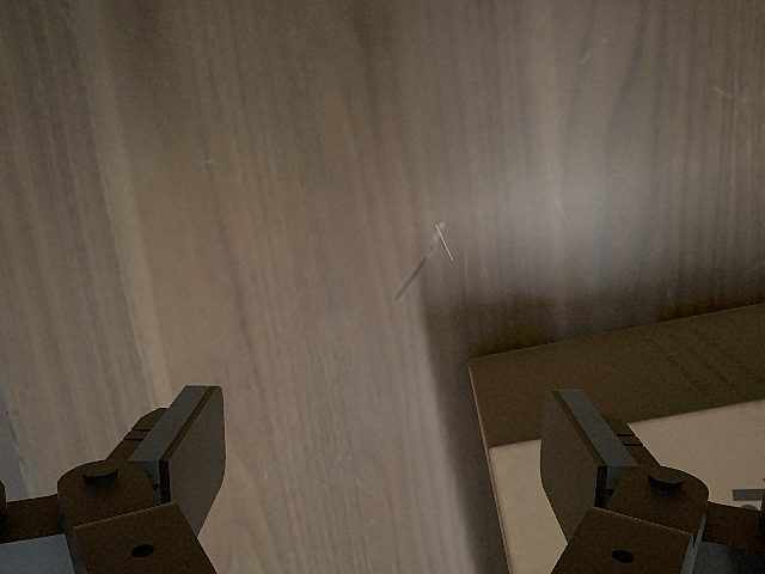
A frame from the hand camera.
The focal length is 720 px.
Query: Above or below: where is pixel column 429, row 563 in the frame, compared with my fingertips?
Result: below
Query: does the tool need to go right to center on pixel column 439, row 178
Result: yes
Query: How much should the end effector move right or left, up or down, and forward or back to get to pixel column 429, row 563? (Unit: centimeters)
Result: 2.1 cm right / 13.6 cm down / 15.3 cm forward
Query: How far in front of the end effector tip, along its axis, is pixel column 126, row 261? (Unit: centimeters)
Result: approx. 15.6 cm
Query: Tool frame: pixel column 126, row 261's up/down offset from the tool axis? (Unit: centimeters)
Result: 0.6 cm up
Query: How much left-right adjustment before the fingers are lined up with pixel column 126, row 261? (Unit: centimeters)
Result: 10.9 cm left
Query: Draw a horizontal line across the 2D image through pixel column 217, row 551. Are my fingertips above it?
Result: yes
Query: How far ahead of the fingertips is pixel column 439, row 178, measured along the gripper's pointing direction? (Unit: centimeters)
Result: approx. 15.2 cm
